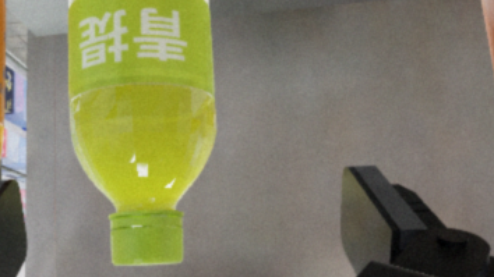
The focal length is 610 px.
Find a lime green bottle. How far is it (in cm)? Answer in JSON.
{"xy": [169, 66], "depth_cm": 24.2}
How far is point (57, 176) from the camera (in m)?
0.498
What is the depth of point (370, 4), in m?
0.490
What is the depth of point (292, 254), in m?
0.458
